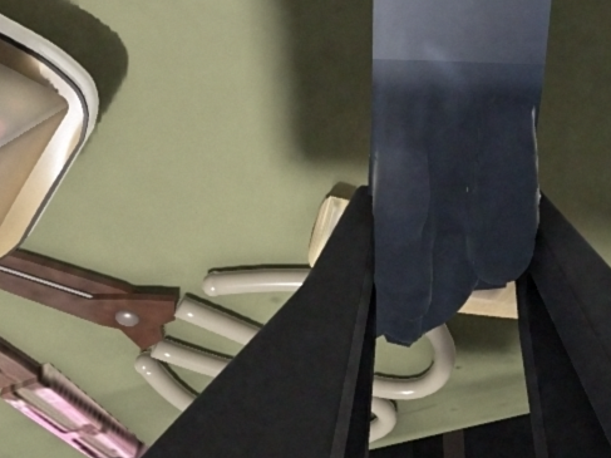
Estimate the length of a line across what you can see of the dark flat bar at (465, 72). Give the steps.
True size ≈ 2.5 cm
Endpoints: (372, 65), (543, 78)
Size in pixels = √((543 − 372)² + (78 − 65)²) = 171 px
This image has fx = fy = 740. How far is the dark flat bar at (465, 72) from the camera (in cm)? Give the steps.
Depth = focal length × true size ÷ size in pixels = 740 × 2.5 ÷ 171 = 10.8 cm
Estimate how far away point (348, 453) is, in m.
0.108
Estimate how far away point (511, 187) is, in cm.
10.6
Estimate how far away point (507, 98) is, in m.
0.109
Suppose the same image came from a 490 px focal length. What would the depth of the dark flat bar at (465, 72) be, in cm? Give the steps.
Depth = focal length × true size ÷ size in pixels = 490 × 2.5 ÷ 171 = 7.2 cm
